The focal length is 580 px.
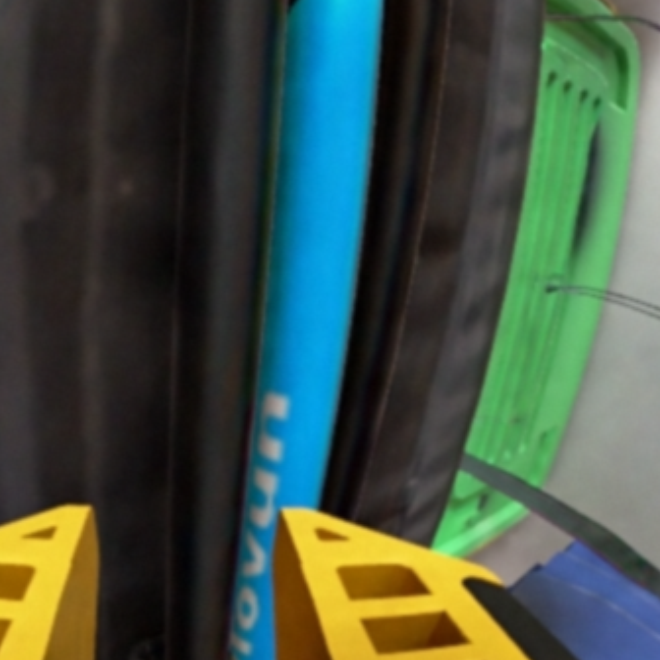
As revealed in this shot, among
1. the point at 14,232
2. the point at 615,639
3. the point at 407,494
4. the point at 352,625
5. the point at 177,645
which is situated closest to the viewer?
the point at 352,625

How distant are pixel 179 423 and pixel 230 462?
11mm

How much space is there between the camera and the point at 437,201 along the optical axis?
15.1 cm

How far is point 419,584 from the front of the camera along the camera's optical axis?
68mm

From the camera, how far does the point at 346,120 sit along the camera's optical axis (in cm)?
9.5

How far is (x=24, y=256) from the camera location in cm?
8.4

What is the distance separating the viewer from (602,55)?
20.18 inches

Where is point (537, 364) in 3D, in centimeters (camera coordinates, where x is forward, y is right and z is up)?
(57.3, 21.6, -3.1)

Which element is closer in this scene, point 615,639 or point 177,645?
point 177,645

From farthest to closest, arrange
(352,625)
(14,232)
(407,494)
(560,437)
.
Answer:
(560,437) > (407,494) > (14,232) > (352,625)

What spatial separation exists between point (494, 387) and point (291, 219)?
46.6cm

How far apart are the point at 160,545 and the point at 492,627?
0.297 feet

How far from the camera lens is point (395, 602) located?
2.43 inches

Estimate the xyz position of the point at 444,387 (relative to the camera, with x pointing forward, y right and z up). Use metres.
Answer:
(0.182, 0.037, -0.018)

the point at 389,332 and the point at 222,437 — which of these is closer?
the point at 222,437

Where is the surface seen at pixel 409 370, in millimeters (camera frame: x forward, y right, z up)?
(165, 23, -11)

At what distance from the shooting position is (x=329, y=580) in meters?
0.066

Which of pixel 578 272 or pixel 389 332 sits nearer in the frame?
pixel 389 332

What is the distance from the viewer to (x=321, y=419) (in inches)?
4.43

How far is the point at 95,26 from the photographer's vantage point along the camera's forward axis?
3.13 inches

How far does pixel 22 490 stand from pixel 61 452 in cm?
1.1

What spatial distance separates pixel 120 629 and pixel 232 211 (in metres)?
0.108

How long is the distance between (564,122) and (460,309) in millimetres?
392
